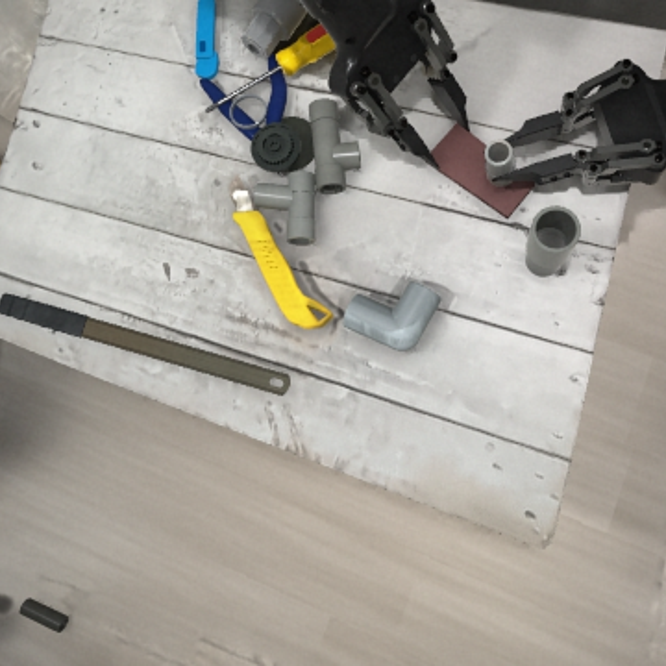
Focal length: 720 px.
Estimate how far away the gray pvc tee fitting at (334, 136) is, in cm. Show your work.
Actual size ≈ 7.5 cm
Edge pixels: (331, 100), (340, 192)
Apparent size = √((340 − 331)² + (192 − 100)²) = 92 px
Depth = focal length × actual size ÷ apparent size = 720 × 7.5 ÷ 92 = 58.7 cm
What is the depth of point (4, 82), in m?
0.89
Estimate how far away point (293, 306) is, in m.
0.58
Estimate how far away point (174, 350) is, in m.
0.59
